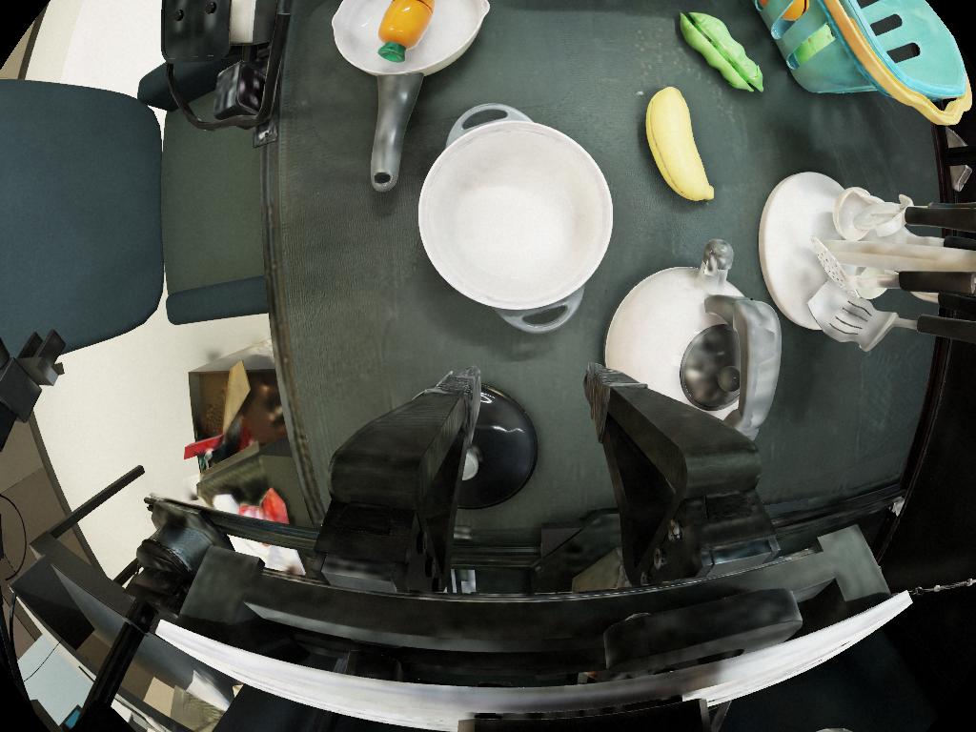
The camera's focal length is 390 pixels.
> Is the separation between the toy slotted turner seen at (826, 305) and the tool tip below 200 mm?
no
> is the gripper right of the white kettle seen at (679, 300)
no
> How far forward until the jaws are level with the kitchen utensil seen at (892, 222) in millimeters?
48 mm
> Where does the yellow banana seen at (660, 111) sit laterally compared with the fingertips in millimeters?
96 mm right
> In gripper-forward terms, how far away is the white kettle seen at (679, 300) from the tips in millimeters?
93 mm
